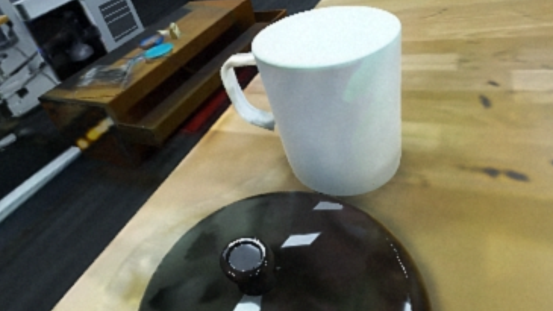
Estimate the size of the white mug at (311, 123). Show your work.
Actual size ≈ 10.0 cm
Endpoints: (311, 10), (311, 189)
Apparent size = 189 - 10 = 179 px
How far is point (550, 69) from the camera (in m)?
0.25
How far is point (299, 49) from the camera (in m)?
0.18
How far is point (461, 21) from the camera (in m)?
0.34
